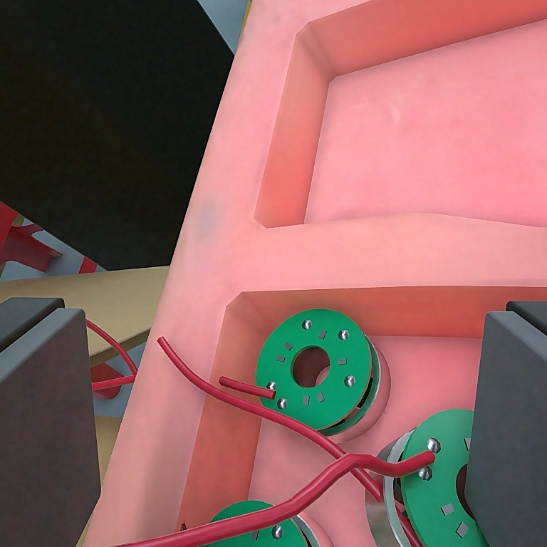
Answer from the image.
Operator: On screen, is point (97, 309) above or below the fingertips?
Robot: In the image, point (97, 309) is above the fingertips.
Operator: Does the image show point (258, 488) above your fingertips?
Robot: No.
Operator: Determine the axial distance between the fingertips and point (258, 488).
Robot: 29 millimetres from the fingertips.
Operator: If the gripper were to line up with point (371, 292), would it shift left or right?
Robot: Should be right.
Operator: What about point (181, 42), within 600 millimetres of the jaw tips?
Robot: Yes
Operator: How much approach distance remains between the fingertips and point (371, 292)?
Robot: That'd be 28 millimetres.
